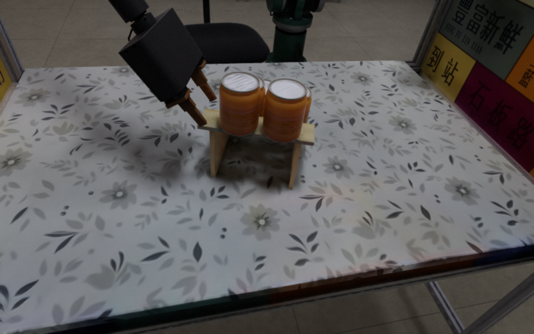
the cylindrical container located at (289, 96) breadth = 6.4 cm
the cylindrical container located at (289, 96) length = 10.3 cm
camera range to the cylindrical container located at (289, 96) = 52.3 cm
